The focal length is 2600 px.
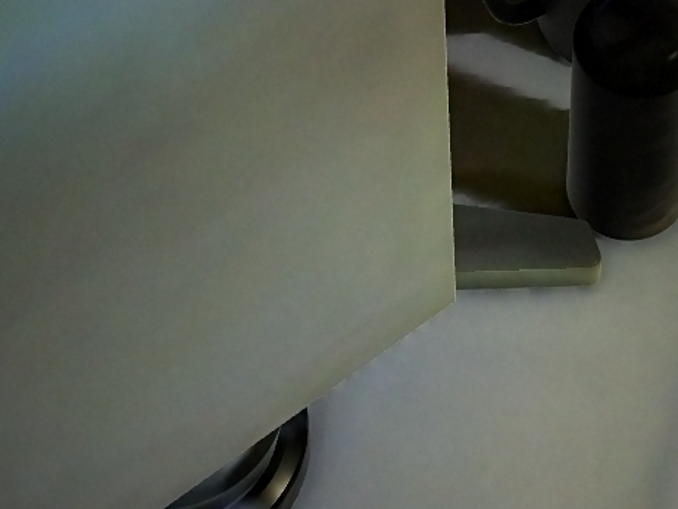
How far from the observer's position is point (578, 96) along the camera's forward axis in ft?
5.018

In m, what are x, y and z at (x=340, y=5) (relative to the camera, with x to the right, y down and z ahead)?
(0.000, -0.085, 0.889)

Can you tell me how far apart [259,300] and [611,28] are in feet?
1.710

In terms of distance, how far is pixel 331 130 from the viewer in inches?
37.53

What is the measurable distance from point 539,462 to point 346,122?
26.00 inches

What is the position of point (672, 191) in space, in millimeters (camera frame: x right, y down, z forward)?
(206, -39, 1604)

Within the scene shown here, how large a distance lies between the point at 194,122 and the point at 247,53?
0.031 metres

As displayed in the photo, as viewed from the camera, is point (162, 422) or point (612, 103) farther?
point (612, 103)

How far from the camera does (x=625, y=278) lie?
1.635 metres

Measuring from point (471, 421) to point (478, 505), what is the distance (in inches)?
2.17

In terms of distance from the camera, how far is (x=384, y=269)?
3.530 ft

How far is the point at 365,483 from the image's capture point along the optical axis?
1.582m

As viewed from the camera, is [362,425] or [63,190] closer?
[63,190]

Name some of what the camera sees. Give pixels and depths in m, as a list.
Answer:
- dark cylindrical container [611, 190]: 1.590 m
- small tapered block [519, 255]: 1.615 m

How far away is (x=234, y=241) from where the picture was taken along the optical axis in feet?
3.181

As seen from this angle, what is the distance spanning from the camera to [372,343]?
1125 mm

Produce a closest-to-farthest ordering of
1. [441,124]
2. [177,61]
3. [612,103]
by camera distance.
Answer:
[177,61], [441,124], [612,103]

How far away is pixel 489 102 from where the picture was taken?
5.576 ft
